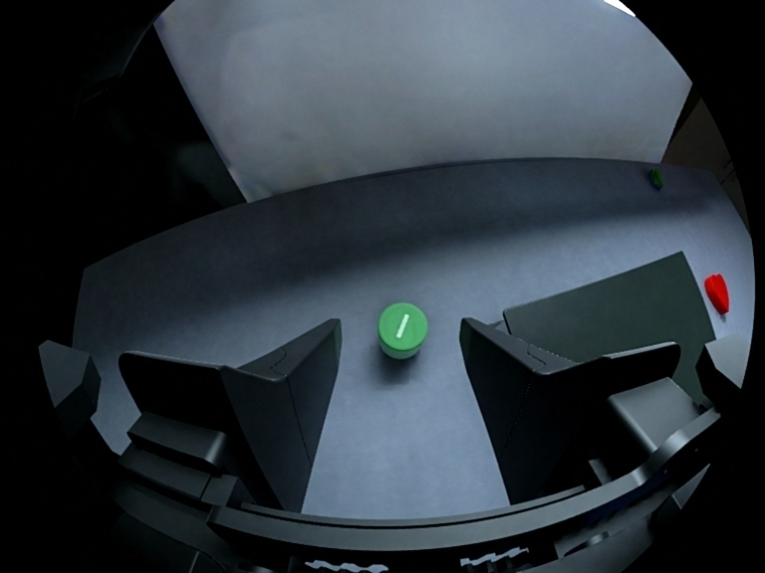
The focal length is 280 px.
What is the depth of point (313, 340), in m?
0.082
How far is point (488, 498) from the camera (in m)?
0.136
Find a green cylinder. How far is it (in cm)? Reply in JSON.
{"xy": [393, 331], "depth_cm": 15.5}
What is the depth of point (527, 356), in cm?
6.7
